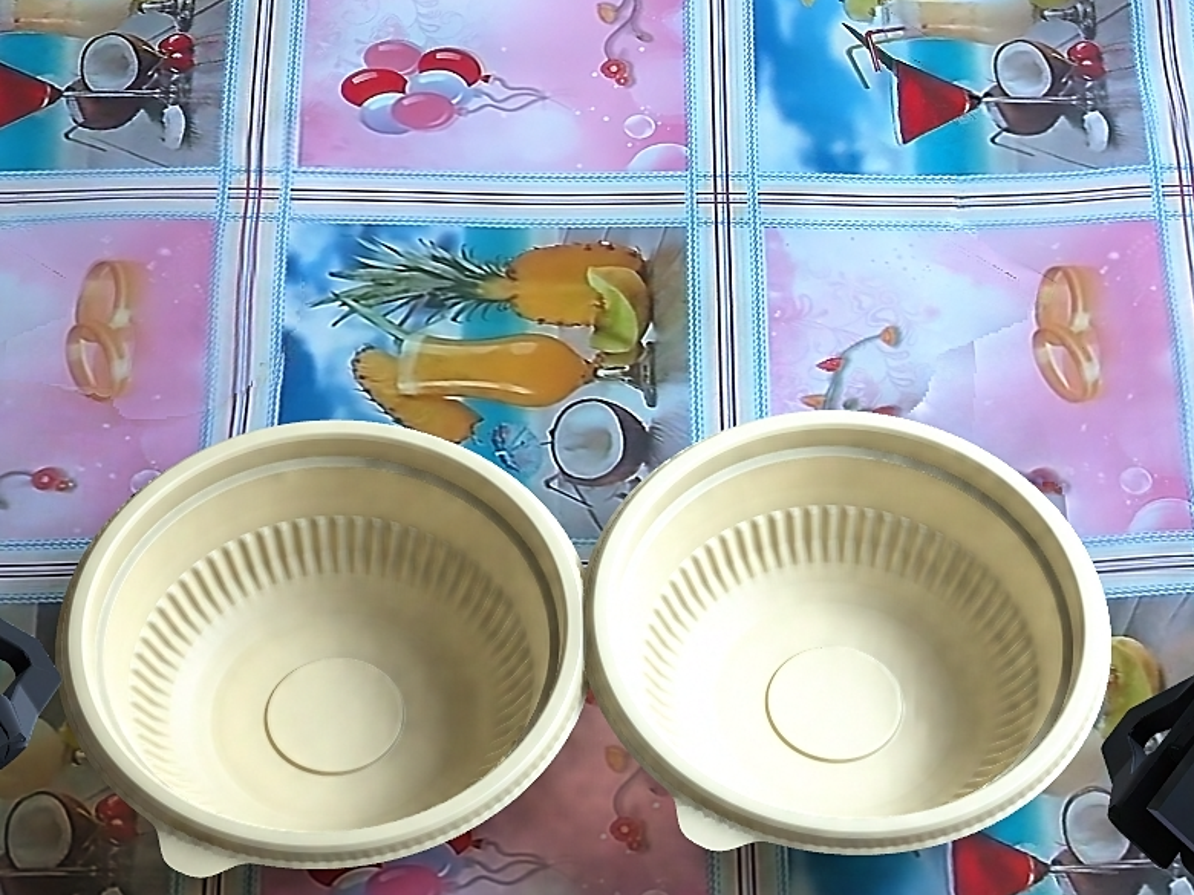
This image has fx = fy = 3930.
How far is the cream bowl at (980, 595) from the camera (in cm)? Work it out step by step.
Physical span ~ 15.0 cm
Edges: (586, 632), (1110, 632)
Span in the image = 1110 - 586 = 524 px
Depth = focal length * physical span / span in the image = 3930 * 15.0 / 524 = 112.5 cm
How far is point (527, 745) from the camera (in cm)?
109.2
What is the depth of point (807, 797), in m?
1.141
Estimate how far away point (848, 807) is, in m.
1.140
